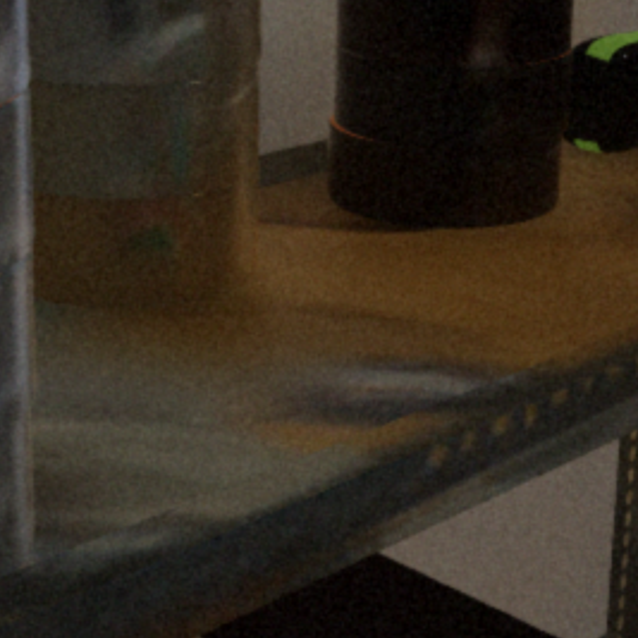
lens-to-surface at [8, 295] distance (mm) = 495
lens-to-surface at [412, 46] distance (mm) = 863
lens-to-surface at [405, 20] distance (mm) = 860
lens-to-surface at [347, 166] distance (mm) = 916
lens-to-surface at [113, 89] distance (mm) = 726
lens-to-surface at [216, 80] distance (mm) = 745
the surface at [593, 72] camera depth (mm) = 1034
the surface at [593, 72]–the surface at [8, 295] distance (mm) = 618
